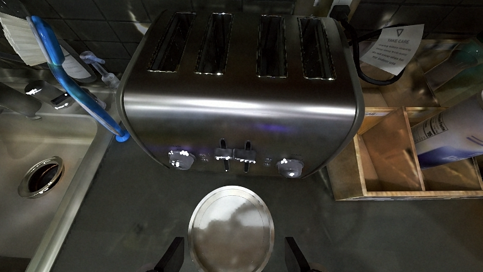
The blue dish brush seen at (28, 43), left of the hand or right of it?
Left.
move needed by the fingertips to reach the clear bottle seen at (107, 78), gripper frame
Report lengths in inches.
Left: 8.9 inches, up: 7.8 inches, forward: 4.7 inches.
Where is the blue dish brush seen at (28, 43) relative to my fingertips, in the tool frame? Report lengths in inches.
Left: 9.2 inches, up: 7.9 inches, forward: 1.0 inches.
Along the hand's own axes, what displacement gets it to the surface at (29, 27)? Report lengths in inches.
Left: 9.3 inches, up: 8.7 inches, forward: 1.0 inches.
